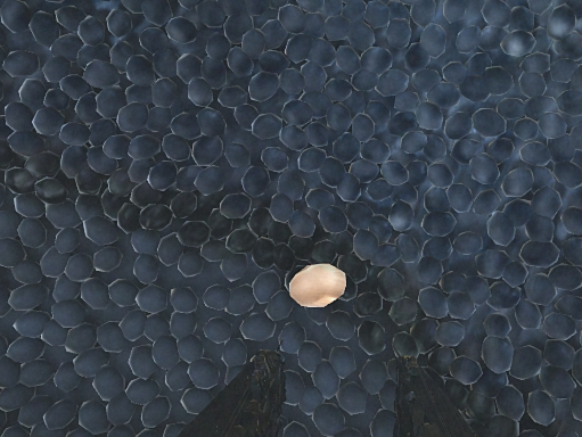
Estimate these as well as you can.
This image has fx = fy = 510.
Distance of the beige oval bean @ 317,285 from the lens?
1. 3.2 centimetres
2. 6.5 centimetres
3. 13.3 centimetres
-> 3.
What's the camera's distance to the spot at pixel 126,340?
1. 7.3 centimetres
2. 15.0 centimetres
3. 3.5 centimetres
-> 2.
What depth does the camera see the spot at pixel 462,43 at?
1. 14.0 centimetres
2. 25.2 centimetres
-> 1.
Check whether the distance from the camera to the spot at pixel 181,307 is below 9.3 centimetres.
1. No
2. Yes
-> 1.
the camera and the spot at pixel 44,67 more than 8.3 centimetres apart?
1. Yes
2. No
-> 1.
